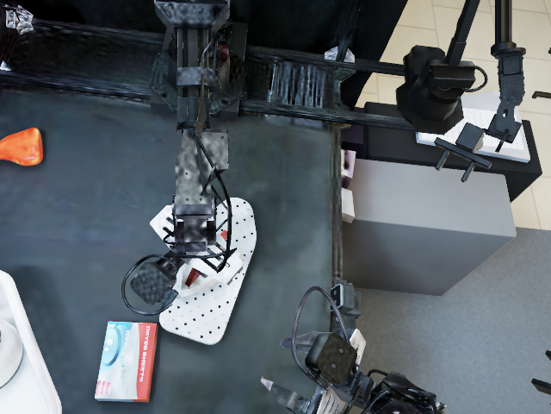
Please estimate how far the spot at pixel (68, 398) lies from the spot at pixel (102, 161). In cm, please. 44.7 cm
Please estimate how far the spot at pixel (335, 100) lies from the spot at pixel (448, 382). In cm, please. 103.6 cm
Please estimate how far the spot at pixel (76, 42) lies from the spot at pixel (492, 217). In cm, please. 114.2 cm
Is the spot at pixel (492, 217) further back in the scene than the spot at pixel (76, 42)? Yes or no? yes
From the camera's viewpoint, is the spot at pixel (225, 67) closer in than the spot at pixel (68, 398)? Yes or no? no
